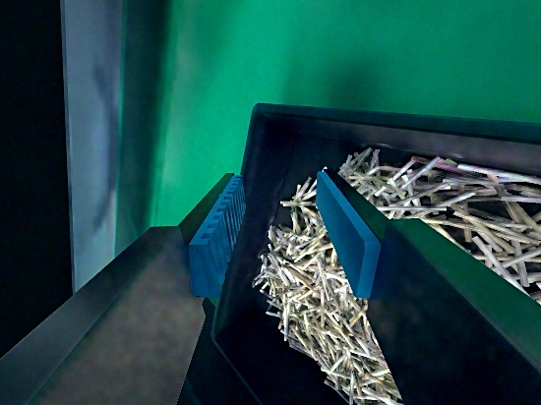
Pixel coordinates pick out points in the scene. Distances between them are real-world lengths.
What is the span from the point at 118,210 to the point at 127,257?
1.774 feet

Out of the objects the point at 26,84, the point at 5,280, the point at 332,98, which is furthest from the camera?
the point at 5,280

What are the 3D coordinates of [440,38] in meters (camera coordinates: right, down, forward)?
(0.079, -0.076, 0.086)

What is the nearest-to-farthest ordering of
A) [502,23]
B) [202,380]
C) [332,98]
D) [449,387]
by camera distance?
[449,387] → [502,23] → [332,98] → [202,380]

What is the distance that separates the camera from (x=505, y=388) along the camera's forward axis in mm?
18

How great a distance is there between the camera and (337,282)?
122 millimetres

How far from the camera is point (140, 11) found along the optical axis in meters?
0.290

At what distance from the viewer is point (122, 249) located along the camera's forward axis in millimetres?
457

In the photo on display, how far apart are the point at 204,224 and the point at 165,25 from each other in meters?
0.332

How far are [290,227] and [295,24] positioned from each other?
0.145m

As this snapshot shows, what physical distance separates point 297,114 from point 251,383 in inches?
6.66

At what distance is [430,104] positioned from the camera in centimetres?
9.1

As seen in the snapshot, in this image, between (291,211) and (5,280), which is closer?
(291,211)

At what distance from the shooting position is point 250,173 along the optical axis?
0.119 metres

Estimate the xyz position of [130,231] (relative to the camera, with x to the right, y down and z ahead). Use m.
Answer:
(-0.295, 0.059, 0.408)

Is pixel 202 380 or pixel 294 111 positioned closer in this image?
pixel 294 111

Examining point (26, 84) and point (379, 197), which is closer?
point (379, 197)

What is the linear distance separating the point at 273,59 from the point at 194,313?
16.9cm

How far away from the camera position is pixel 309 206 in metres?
0.134

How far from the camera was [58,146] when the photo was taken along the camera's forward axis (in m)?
0.480

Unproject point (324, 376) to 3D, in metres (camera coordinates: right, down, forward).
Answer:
(0.038, 0.122, 0.140)

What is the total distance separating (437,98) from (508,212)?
2.24 inches

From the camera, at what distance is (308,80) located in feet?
0.420
